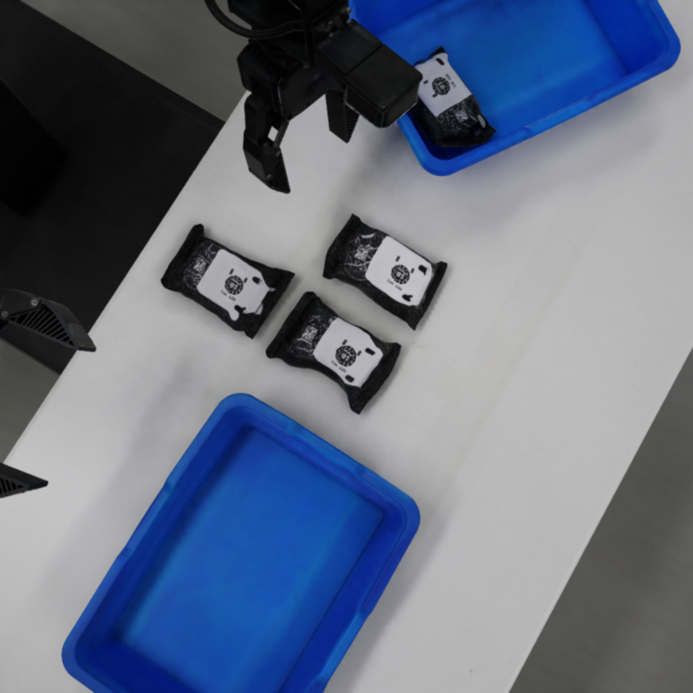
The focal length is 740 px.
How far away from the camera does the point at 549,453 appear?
82.4cm

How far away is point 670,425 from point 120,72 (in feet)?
4.37

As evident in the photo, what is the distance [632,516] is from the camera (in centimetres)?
155.6

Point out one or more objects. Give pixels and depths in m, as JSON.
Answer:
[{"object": "blue bin", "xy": [228, 557], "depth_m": 0.801}, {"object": "black packet", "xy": [457, 112], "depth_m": 0.836}]

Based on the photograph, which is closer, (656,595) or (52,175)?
(52,175)

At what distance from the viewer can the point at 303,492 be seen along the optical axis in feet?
2.66

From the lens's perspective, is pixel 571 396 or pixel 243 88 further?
pixel 243 88

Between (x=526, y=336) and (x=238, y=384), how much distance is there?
331mm

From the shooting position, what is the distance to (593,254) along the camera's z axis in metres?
0.86

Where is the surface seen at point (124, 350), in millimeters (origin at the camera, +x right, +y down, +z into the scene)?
(-250, 4, 832)

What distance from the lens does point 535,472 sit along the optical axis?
32.31 inches

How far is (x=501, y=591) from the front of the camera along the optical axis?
2.634 ft

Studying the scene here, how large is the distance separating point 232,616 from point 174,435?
0.20 m

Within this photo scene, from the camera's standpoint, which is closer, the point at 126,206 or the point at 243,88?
the point at 126,206

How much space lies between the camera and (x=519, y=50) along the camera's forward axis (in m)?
0.89

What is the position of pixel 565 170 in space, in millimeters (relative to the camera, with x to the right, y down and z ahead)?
(258, -207, 869)

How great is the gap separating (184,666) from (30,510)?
238mm

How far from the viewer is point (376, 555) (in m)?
0.76
